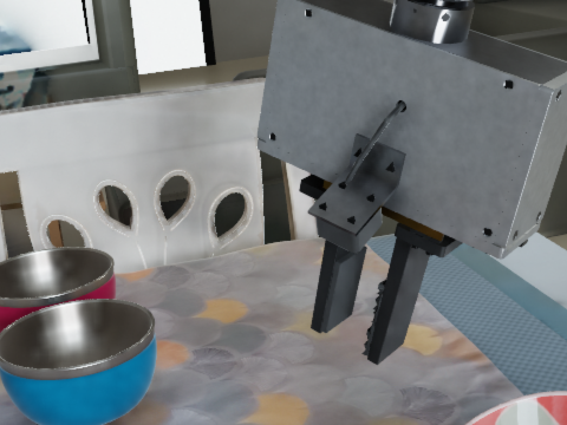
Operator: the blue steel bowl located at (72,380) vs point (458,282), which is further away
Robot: Point (458,282)
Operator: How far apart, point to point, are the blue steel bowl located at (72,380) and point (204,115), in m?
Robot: 0.487 meters
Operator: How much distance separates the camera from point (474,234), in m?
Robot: 0.438 meters
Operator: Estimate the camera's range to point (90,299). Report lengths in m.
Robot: 0.788 meters
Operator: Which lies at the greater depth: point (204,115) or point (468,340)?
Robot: Point (204,115)
